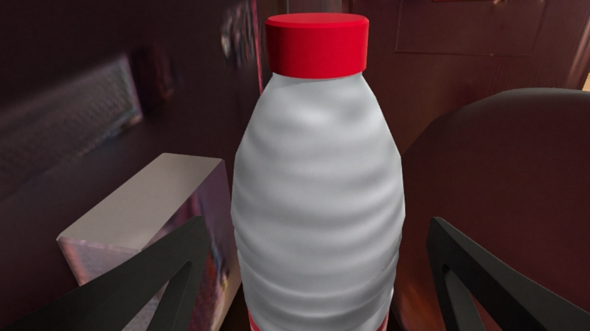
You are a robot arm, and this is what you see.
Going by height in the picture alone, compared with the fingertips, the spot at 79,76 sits higher.
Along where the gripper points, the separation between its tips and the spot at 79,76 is 7 cm.
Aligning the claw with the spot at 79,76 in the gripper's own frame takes 13 cm to the left and 3 cm up.
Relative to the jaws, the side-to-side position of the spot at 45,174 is 13 cm to the left.
